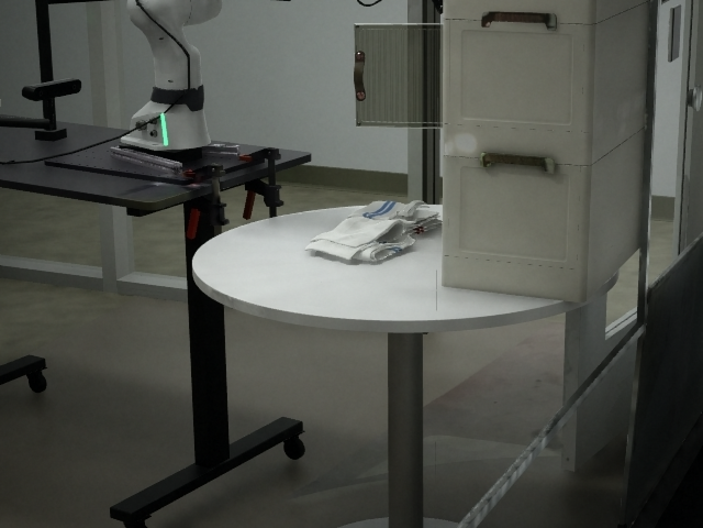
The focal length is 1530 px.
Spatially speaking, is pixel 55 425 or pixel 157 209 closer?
pixel 157 209

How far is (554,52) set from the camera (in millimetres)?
2844

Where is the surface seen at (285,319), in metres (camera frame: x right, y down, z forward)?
(-0.127, 0.106, 2.927)

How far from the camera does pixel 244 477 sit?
3984 mm

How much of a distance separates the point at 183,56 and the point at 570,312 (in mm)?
1151

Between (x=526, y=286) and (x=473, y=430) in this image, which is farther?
(x=473, y=430)

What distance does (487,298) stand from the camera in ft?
9.775

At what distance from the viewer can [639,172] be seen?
3.243 meters

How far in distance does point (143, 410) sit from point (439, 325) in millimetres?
1789

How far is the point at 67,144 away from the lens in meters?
3.981

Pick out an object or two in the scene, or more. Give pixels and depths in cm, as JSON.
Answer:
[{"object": "white storage cabinet", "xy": [571, 108], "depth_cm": 285.5}, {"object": "white cloth", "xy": [349, 232], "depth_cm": 335.1}]

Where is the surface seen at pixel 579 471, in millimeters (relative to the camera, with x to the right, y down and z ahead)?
(595, 540, 3996)

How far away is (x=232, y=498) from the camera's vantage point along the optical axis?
12.671 ft

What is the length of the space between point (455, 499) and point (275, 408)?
796 mm

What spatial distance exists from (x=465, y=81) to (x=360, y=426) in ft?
5.276

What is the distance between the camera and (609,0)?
287.5 cm

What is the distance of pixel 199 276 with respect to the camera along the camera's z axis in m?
3.151

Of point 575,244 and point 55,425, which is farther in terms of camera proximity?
point 55,425
